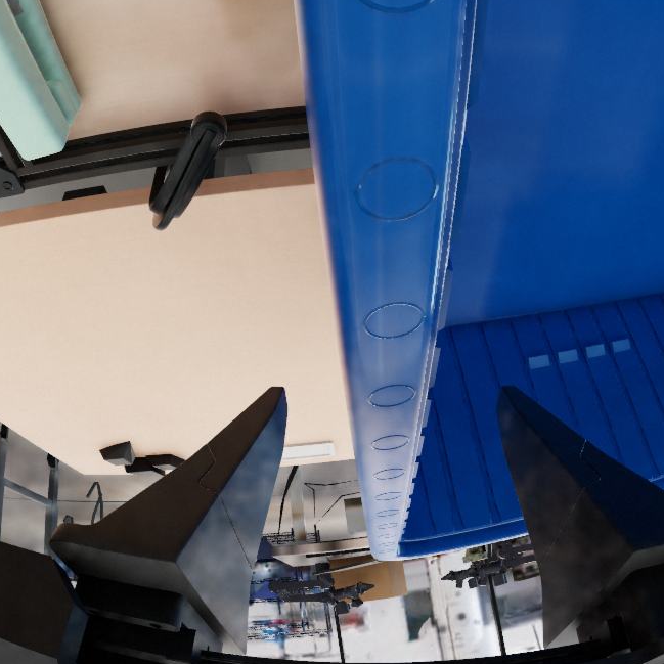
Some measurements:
Q: Can you tell how far point (305, 325) is from the camera?
A: 52.3 centimeters.
Q: Give the depth of point (581, 367) relative to the camera.
A: 42.3 centimeters.
Q: Find which of point (185, 256) and point (78, 216) lies farther from the camera.
A: Point (185, 256).
Q: Would you say point (238, 268) lies more than 20 centimeters from where the camera is?
A: Yes.
Q: What depth does the camera see point (142, 311) at?
A: 47.2 centimeters.
Q: Point (142, 311) and point (78, 216): distance?
A: 13.9 centimeters.
Q: Any idea how far point (581, 367) is from point (185, 256)?
A: 36.7 centimeters.
Q: Tell me the distance from the camera to point (577, 378).
A: 41.8 centimeters.
